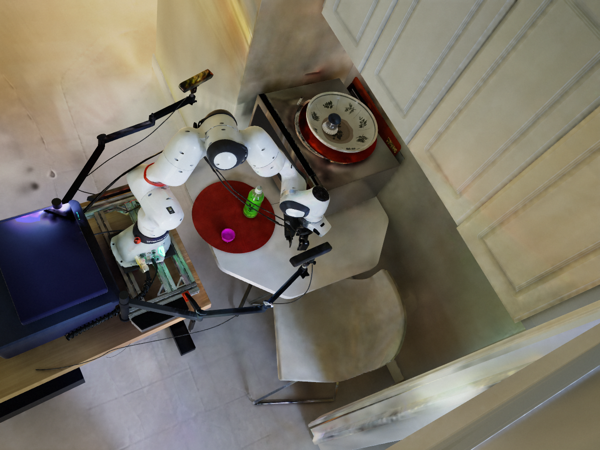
Operator: Check whether the distance from the camera to the spot at 466,55 exceeds 0.6 metres. Yes or no?
Robot: yes
Operator: is the camera less than 4 metres away from the large bowl at 353,131
Yes or no?
Robot: yes
Operator: Where along the depth axis is the chair at 321,346, counting from the camera? Measure in meters.
Robot: 2.21
Operator: Find the depth of the spot at 430,88. Measure in meters.
Robot: 1.47
Operator: Tell me whether the cabinet door at 429,53 is closer to the camera than the spot at 511,48. Yes or no?
Robot: no
Operator: Checking: how far is the spot at 436,188 from my camera right now? Measure in meters.
Robot: 1.56
